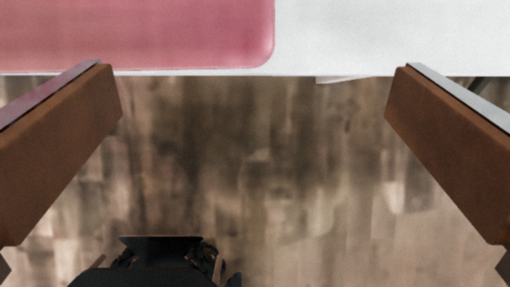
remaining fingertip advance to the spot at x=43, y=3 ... 22.8 cm.
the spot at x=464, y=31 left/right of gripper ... Right.
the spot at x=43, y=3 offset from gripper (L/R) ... Left: 19.2 cm.
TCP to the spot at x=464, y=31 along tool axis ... 22.2 cm.
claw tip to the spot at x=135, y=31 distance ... 24.6 cm.
